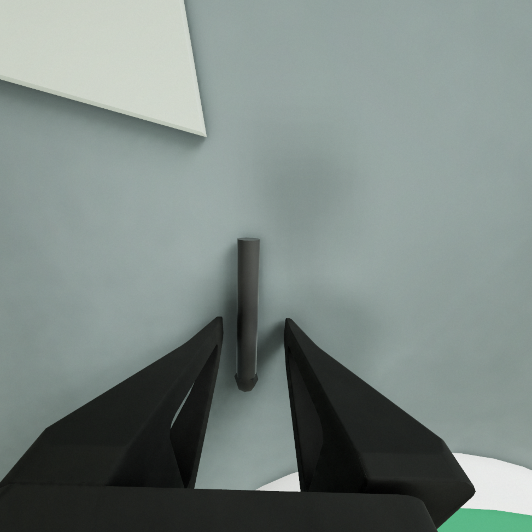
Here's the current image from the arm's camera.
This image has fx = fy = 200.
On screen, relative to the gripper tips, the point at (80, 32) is higher.
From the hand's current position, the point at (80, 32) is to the left.
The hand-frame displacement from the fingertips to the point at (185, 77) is 3 cm left, 11 cm up and 1 cm forward.
